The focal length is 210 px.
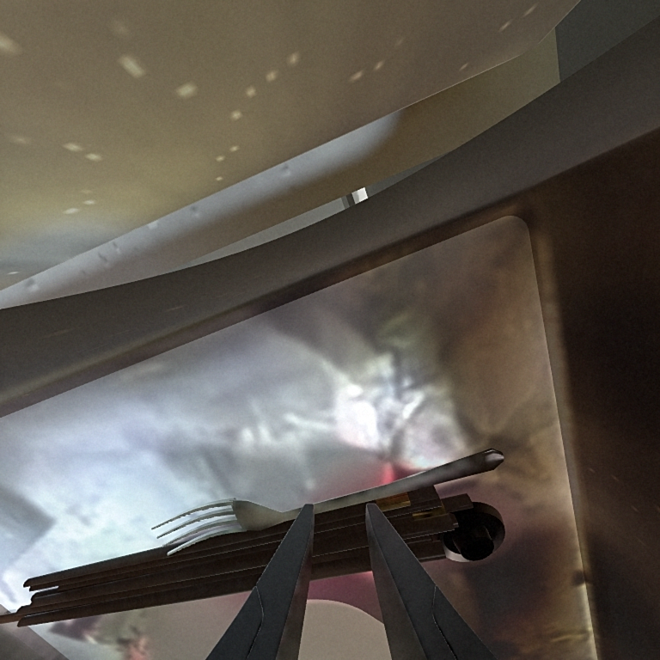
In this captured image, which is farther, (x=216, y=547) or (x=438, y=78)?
(x=216, y=547)

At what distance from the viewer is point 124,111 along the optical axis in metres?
0.04

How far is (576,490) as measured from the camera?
116 millimetres

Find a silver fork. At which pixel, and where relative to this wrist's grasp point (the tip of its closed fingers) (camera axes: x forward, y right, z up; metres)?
(248, 513), offset (0.018, -0.046, -0.017)

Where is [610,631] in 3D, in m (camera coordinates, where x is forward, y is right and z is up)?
(0.140, 0.184, -0.198)

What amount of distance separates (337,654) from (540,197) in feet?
0.70

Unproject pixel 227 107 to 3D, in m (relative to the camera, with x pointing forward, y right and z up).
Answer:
(0.043, -0.021, 0.045)

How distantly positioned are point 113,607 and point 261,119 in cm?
23.4

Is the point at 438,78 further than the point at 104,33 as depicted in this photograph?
Yes

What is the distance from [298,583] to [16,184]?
4.52 inches

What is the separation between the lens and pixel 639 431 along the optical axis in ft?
0.26

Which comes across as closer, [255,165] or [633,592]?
[255,165]

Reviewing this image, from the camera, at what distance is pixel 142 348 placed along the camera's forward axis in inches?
3.54

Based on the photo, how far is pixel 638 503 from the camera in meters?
0.09

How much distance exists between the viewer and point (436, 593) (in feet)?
0.18

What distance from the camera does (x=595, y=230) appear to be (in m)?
0.07

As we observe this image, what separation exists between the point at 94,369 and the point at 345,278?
0.379 ft

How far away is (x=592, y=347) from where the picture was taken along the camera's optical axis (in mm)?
85
